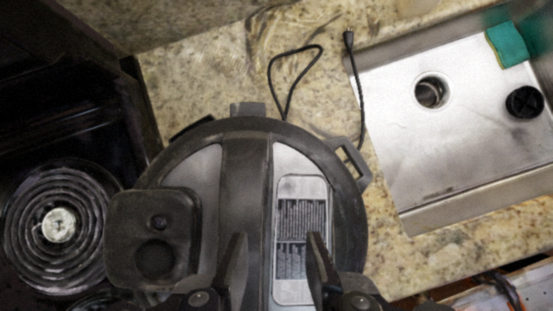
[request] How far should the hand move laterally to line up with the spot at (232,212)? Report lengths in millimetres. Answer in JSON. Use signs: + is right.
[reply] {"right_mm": -28}
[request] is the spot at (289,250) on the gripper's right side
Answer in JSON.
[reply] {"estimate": true}
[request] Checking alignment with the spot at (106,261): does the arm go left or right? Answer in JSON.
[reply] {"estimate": "left"}
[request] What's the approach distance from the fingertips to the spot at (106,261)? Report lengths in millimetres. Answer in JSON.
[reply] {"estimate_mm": 68}
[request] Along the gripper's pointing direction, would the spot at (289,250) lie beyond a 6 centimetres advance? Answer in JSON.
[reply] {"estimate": true}
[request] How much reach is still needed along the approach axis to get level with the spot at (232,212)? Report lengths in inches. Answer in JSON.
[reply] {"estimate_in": 1.4}
